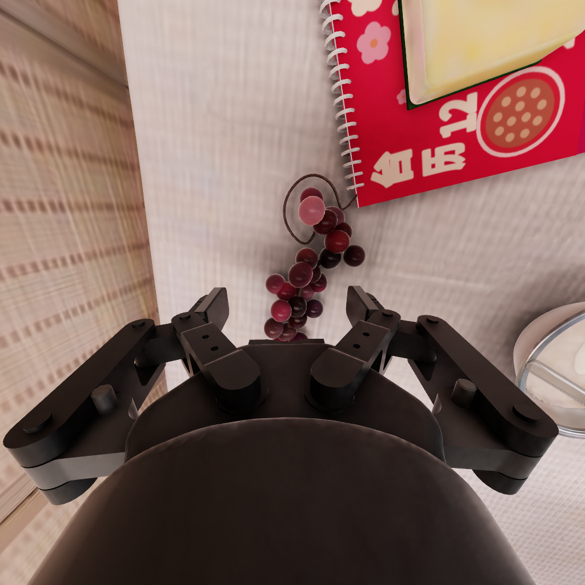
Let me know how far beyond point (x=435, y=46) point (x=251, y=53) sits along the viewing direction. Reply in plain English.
4.5 cm farther.
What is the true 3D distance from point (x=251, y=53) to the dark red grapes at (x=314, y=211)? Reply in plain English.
My estimate is 12.6 cm.
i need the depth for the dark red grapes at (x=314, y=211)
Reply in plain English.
It's roughly 14.5 cm from the lens.
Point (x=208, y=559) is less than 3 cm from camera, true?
Yes
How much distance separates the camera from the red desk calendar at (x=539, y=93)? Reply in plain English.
I'd estimate 13.7 cm.
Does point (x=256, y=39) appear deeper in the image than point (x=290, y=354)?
Yes
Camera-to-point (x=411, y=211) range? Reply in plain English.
Close to 18.2 cm.
